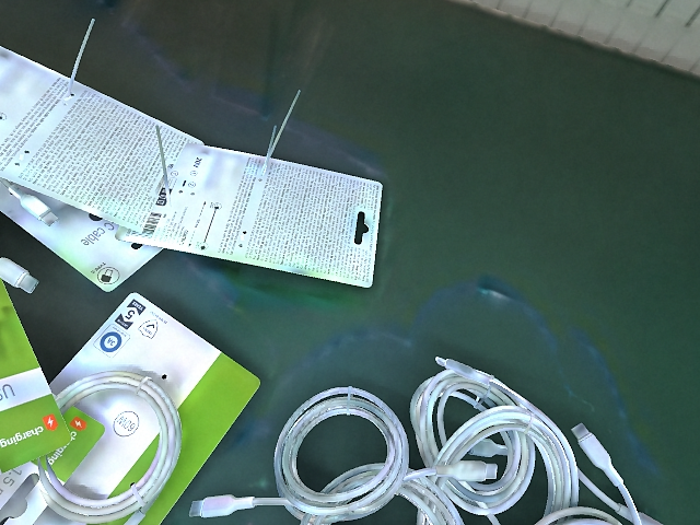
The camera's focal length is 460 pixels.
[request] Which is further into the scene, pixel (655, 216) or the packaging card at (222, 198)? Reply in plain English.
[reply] Measured from the camera, the farther of pixel (655, 216) and the packaging card at (222, 198) is pixel (655, 216).
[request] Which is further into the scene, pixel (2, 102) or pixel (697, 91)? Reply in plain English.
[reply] Measured from the camera, the farther of pixel (2, 102) and pixel (697, 91) is pixel (697, 91).
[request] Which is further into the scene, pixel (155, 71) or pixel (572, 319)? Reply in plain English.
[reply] Measured from the camera, the farther of pixel (155, 71) and pixel (572, 319) is pixel (155, 71).
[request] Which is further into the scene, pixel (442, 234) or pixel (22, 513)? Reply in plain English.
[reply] Measured from the camera, the farther of pixel (442, 234) and pixel (22, 513) is pixel (442, 234).
